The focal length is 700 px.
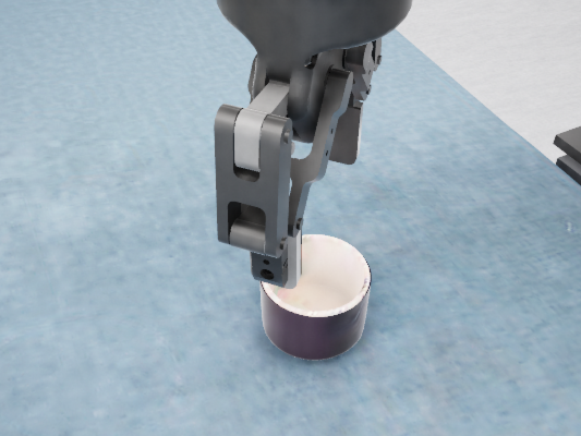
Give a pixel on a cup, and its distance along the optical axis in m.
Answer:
[311,315], 0.346 m

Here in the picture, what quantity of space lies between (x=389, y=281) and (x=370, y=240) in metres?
0.04

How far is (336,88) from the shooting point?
27.0 cm

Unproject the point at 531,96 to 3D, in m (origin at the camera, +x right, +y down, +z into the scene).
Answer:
(0.683, -0.345, 1.972)

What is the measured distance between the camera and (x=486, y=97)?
1963 millimetres

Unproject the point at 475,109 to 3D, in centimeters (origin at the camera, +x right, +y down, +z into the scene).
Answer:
(15.0, -8.8, 56.2)

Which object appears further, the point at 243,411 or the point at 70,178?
the point at 70,178

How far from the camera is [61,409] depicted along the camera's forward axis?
0.35 m

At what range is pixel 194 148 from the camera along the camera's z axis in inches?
20.31

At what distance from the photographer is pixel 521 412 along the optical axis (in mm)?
354

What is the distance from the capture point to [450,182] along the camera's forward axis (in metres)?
0.49

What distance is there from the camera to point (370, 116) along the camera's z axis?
1.812 feet

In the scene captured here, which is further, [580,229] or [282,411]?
[580,229]

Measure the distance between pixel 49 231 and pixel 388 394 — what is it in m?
0.24

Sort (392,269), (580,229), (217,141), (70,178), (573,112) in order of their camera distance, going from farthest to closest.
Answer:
(573,112) > (70,178) > (580,229) > (392,269) > (217,141)

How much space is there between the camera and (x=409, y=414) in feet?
1.16

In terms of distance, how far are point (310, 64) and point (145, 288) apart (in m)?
0.21

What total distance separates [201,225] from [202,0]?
33.2cm
